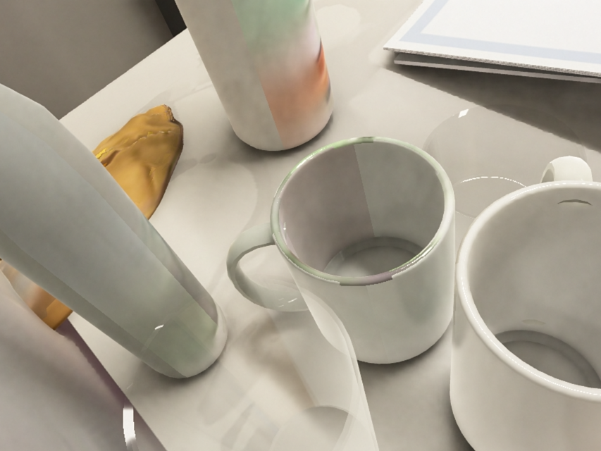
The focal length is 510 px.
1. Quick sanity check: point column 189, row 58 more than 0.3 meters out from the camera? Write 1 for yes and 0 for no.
1
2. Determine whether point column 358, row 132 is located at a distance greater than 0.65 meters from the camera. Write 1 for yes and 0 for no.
0
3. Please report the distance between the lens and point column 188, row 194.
~0.369 meters
